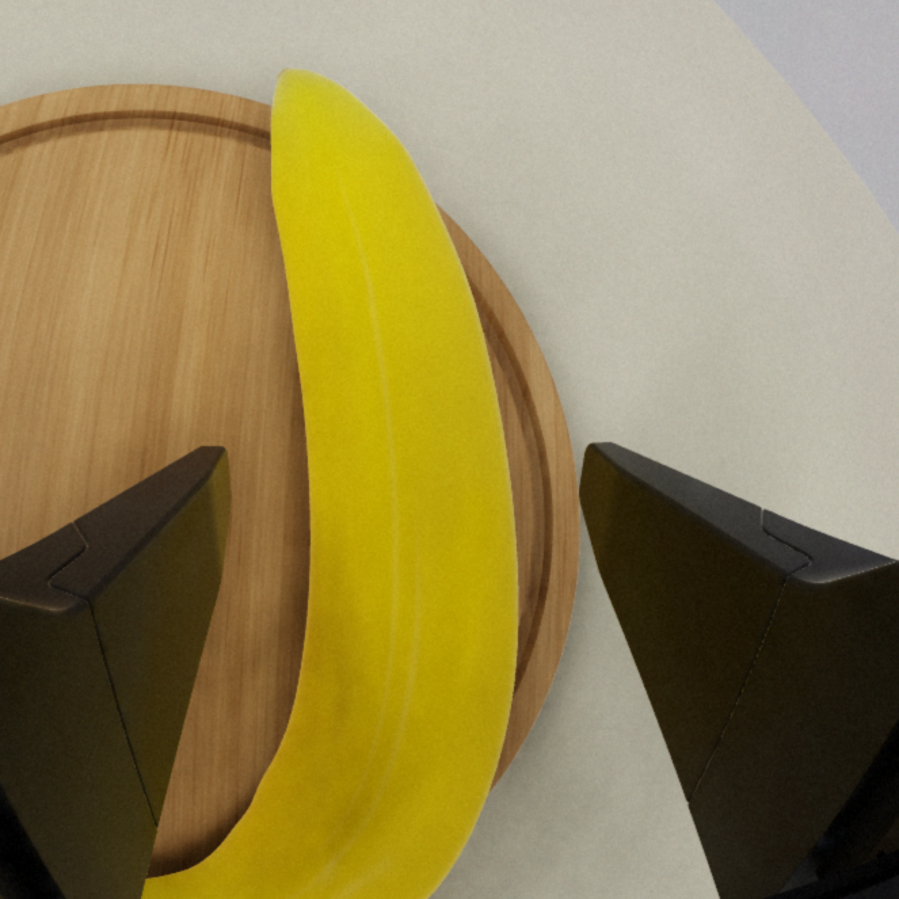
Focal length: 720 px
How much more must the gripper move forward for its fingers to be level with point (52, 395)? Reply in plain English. Something like 21 mm.
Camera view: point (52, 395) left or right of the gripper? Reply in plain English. Confirmed: left.
